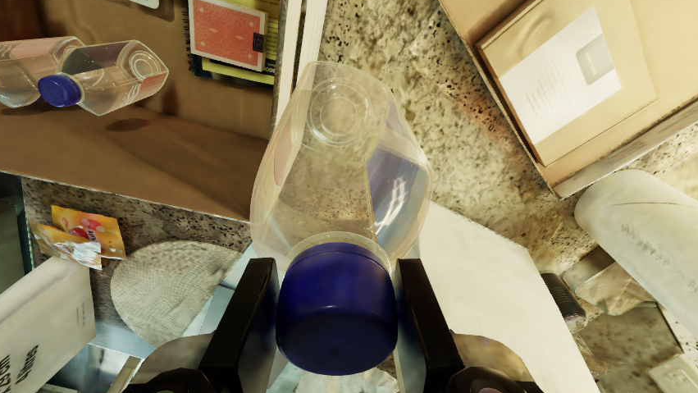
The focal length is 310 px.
Input: Estimate depth: the clear blue capped bottle seen at (312, 194). Give it in m. A rough figure will do.
Output: About 0.09 meters
Input: Please tell me how far I should go up or down in the end effector's frame to center on the clear blue capped bottle seen at (312, 194). Give it in m. A rough figure will do.
Output: Up by 0.02 meters
